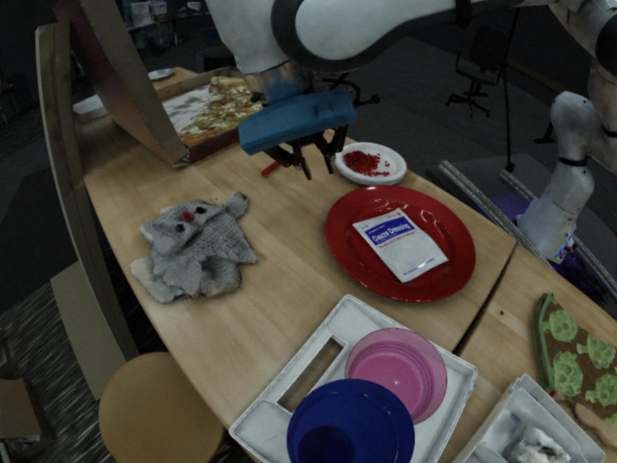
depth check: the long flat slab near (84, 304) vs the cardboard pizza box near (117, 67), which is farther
the long flat slab
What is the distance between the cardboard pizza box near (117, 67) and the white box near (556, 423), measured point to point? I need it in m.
0.814 meters
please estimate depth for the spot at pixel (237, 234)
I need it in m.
0.496 meters
